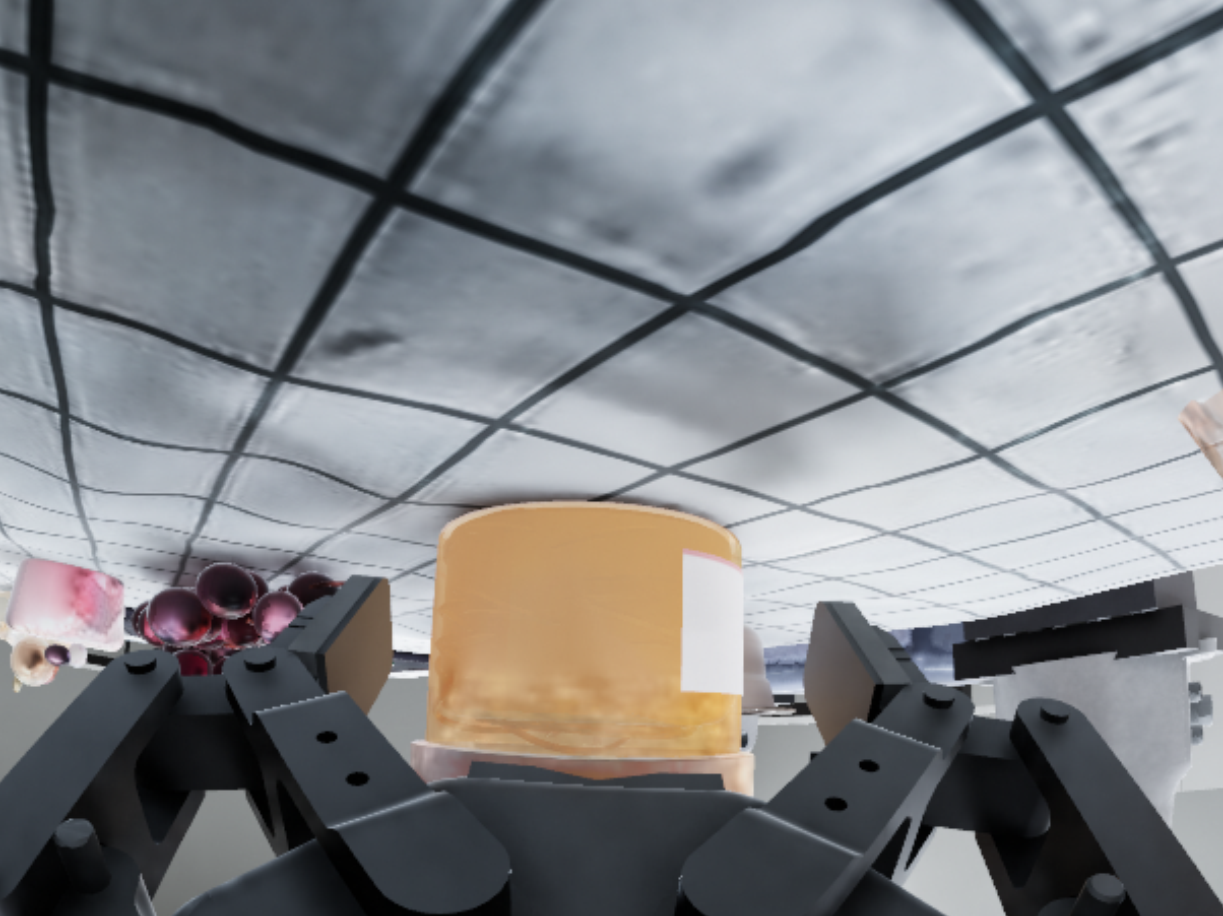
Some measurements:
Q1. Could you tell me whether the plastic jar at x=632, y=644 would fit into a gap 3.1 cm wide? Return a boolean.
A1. False

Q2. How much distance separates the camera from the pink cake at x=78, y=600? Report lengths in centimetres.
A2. 29.8 cm

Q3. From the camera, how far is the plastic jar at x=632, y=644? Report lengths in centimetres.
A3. 15.2 cm

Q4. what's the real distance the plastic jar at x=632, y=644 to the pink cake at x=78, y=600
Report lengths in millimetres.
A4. 293 mm

